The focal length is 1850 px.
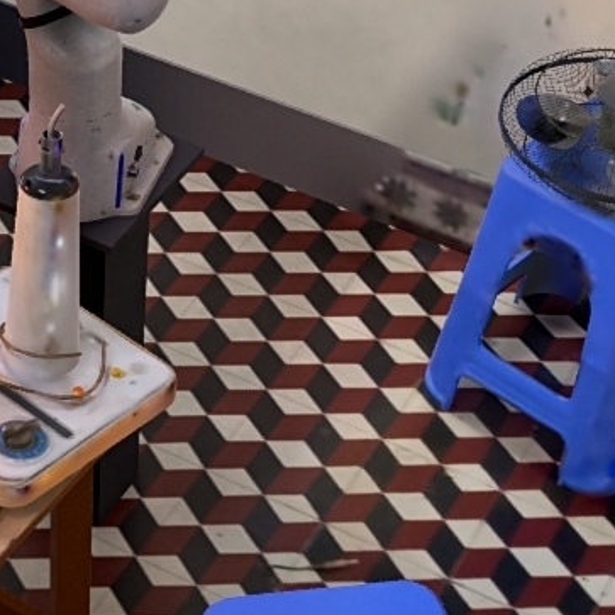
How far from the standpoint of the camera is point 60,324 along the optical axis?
6.451 feet

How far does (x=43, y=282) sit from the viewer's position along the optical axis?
75.88 inches

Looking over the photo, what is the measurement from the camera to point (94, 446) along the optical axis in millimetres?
1946

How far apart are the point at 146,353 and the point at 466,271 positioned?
86.9 centimetres

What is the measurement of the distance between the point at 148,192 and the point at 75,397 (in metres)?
0.42

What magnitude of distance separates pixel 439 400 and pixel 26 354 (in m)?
1.09

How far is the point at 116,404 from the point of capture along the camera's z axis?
1986 millimetres

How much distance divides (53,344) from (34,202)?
7.08 inches

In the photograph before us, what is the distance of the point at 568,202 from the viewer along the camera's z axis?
8.643 ft

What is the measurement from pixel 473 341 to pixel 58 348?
1.00 metres

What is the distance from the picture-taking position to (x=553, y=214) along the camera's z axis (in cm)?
265.0

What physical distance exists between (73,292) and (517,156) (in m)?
0.84

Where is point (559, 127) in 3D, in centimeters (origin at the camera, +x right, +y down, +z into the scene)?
(34.3, -24.5, 254.9)

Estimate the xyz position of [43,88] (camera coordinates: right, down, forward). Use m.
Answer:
(-0.310, -0.256, 2.158)

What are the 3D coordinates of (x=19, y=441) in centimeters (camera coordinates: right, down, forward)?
(-29.7, 13.8, 190.5)

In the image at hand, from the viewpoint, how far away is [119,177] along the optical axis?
2243 millimetres

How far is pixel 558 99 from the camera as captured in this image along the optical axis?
2592 millimetres

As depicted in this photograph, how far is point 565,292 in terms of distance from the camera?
3.16m
